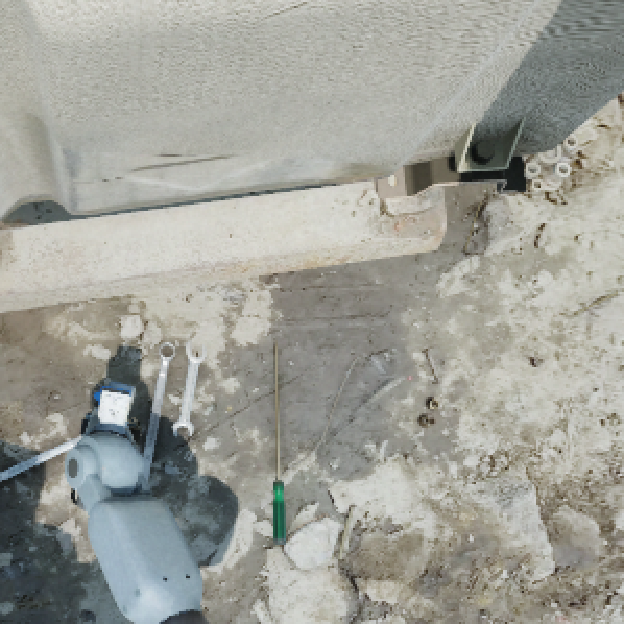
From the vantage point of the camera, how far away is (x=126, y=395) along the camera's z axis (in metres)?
1.21

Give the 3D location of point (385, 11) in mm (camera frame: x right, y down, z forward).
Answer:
(44, -194, 643)

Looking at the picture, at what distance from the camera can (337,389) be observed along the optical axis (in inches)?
62.64

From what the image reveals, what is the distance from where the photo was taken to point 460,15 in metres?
0.67

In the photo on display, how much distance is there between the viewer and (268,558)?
1.50 metres

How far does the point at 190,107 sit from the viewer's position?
2.344 feet

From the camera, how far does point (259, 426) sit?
5.075 ft

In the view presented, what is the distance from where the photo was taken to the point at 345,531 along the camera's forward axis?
153.1cm

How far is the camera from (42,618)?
1.40m

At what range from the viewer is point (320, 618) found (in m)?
1.50
